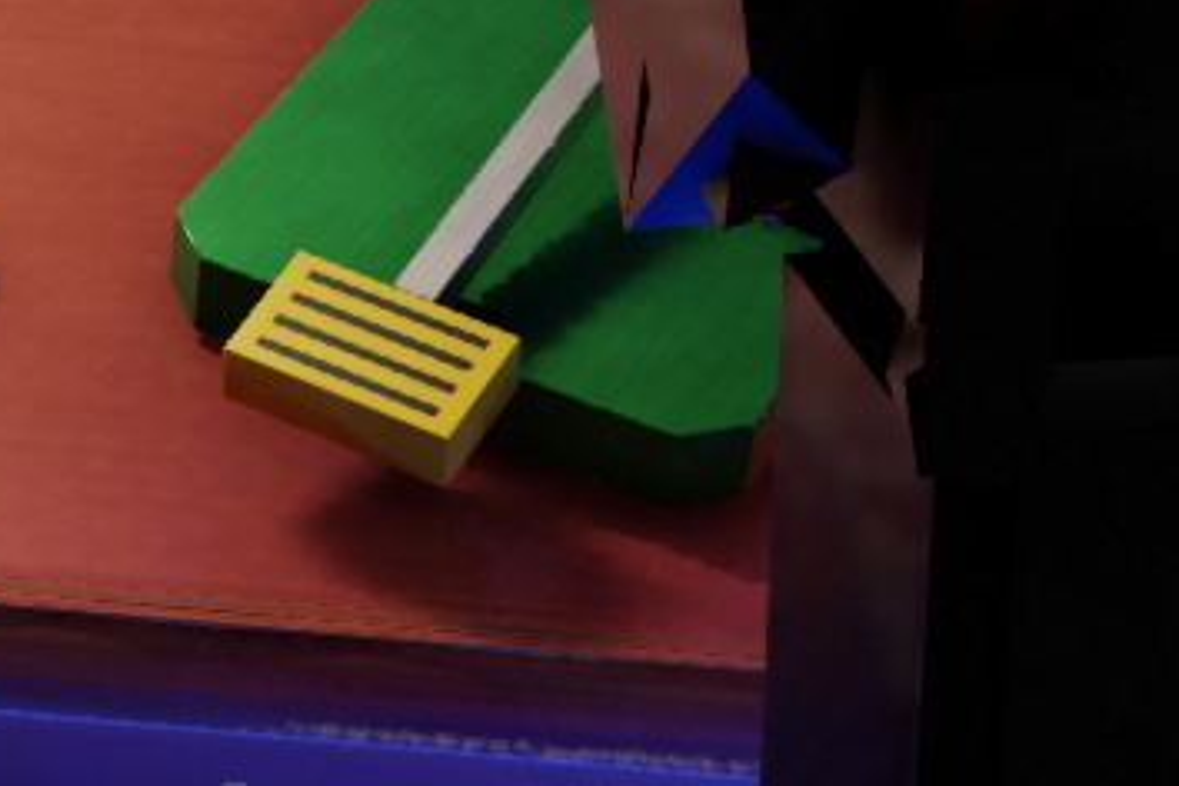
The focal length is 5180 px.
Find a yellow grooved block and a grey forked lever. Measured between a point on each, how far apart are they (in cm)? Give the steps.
Yellow grooved block: at (434, 394), depth ~ 85.7 cm
Grey forked lever: at (547, 134), depth ~ 90.5 cm
Offset in the image plane ~ 4.8 cm
Depth offset = 90.5 - 85.7 = 4.8 cm
Total distance = sqrt(offset in the image plane**2 + depth offset**2) = sqrt(4.8**2 + 4.8**2) = 6.8 cm
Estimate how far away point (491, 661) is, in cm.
84.7
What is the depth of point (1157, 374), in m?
0.381
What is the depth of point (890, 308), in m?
0.433
